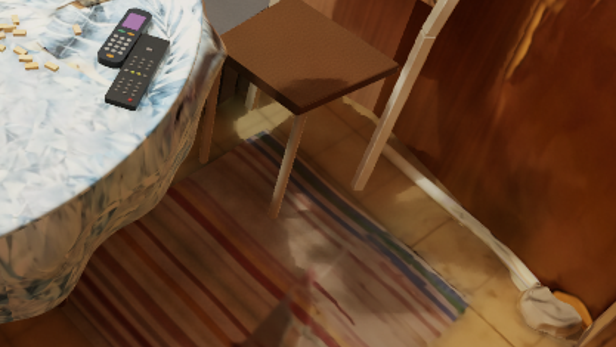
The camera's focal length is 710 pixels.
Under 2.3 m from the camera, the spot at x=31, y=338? Yes
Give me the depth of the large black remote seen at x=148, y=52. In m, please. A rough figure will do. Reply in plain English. 1.1 m.
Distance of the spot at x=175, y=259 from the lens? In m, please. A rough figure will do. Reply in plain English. Its depth is about 1.7 m.
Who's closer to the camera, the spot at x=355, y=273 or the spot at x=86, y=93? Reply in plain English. I'd say the spot at x=86, y=93.
